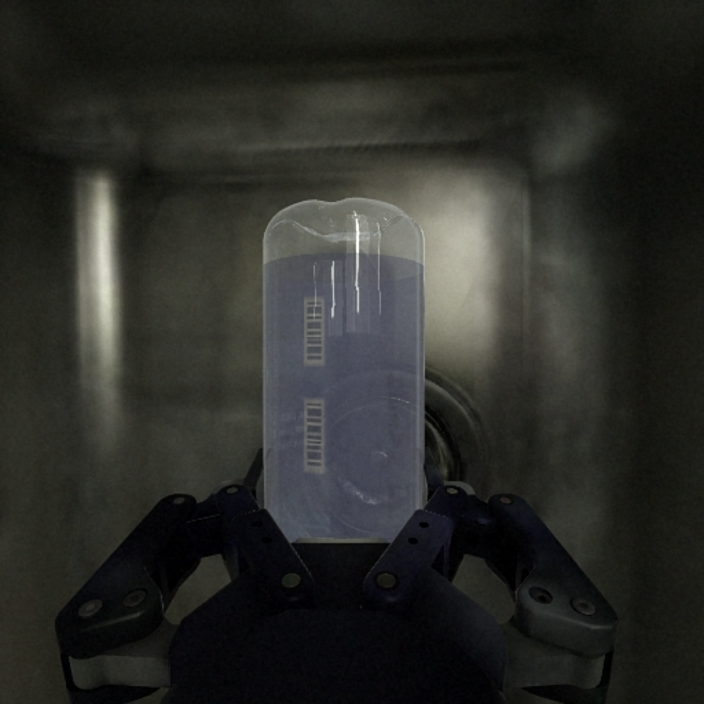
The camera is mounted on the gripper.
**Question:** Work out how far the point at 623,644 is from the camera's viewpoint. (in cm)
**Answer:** about 19.7 cm

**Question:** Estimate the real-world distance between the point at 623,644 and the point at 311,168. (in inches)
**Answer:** about 11.0 in

